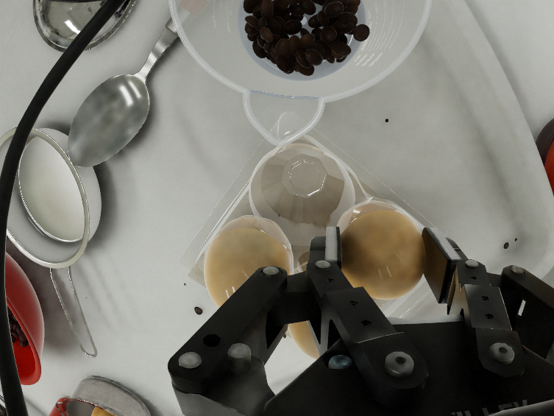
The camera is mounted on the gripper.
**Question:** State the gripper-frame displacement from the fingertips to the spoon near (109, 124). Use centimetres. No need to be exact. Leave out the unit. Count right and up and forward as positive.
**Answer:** (-15, +6, +2)

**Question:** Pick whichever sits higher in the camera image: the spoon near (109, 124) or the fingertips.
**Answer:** the spoon near (109, 124)

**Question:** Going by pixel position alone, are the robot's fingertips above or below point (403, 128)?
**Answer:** below

